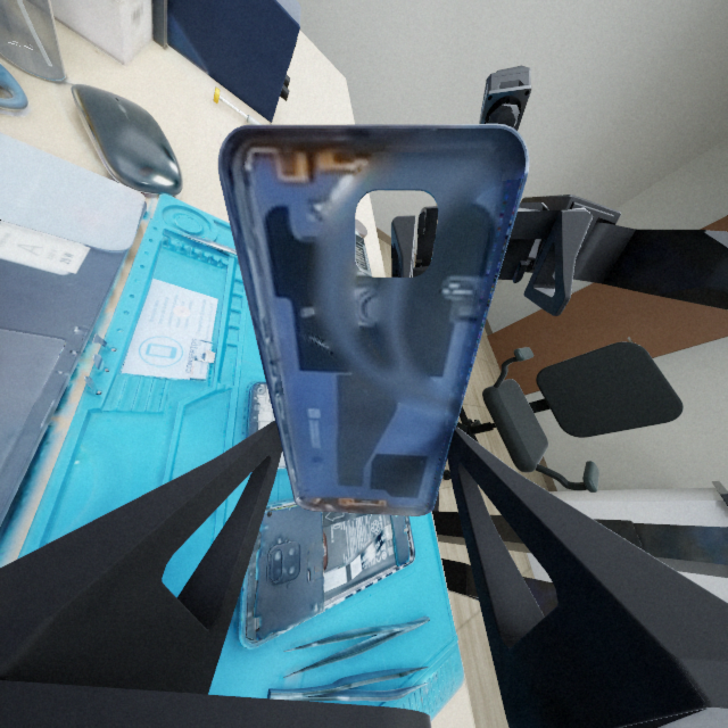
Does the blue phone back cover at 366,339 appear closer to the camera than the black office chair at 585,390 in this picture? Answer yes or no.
Yes.

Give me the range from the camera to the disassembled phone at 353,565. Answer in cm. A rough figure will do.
19 centimeters.

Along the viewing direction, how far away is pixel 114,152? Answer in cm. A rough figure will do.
20 centimeters.

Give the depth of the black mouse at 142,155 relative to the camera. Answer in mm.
216 millimeters.

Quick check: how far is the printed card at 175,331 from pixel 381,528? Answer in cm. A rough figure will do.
25 centimeters.

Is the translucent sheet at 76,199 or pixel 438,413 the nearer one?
Pixel 438,413.

